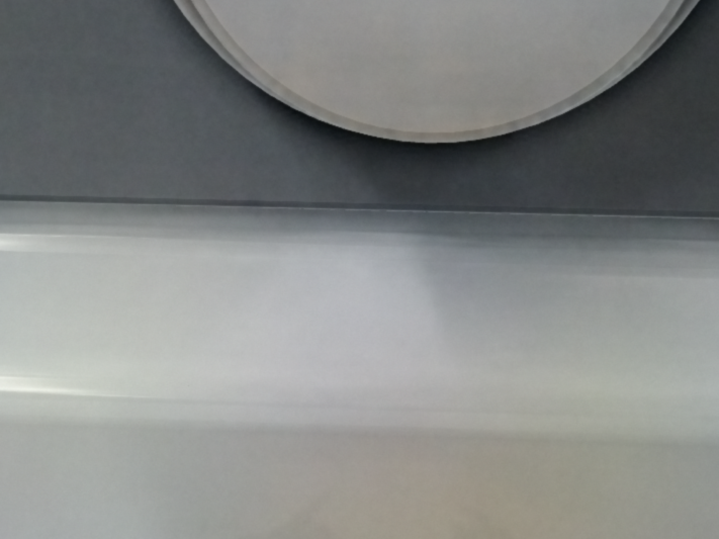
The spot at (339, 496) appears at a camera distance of 108 millimetres.
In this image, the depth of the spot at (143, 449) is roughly 106 millimetres.
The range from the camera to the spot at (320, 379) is 104 millimetres.
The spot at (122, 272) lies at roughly 113 millimetres from the camera.
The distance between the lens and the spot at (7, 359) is 106 millimetres.
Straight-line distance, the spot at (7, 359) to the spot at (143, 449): 15 millimetres.
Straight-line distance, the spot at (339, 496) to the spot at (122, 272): 30 millimetres.
